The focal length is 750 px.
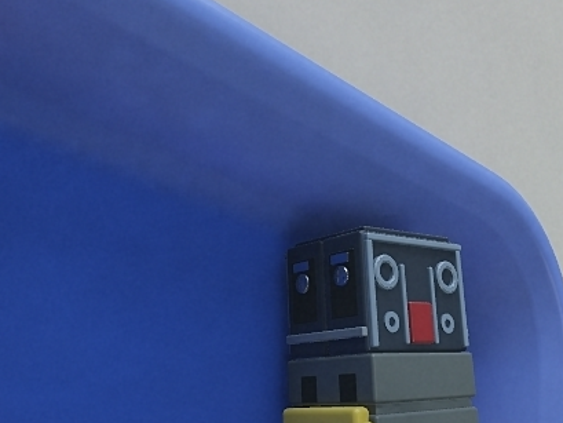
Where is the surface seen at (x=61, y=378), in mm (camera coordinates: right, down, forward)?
(-38, 29, 134)

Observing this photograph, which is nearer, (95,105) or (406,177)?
(95,105)

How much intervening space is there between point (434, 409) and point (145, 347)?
0.060m

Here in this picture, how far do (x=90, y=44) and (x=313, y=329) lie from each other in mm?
76

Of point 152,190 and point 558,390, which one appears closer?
point 152,190

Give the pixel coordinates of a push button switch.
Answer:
[408, 328]

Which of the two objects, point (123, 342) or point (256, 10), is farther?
point (256, 10)

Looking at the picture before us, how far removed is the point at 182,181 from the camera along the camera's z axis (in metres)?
0.155

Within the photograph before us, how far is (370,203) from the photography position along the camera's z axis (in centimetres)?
17.5

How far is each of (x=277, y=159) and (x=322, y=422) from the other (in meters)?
0.053

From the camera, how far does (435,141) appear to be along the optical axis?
0.550 ft

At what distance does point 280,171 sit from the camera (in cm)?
15.9

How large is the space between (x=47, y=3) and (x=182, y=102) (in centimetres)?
3.1

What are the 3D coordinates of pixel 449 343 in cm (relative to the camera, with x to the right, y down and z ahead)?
(3.7, 2.9, 16.5)

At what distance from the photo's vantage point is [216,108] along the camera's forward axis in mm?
140

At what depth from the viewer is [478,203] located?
0.598ft

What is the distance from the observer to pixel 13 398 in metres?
0.128

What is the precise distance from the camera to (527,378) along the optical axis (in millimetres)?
198
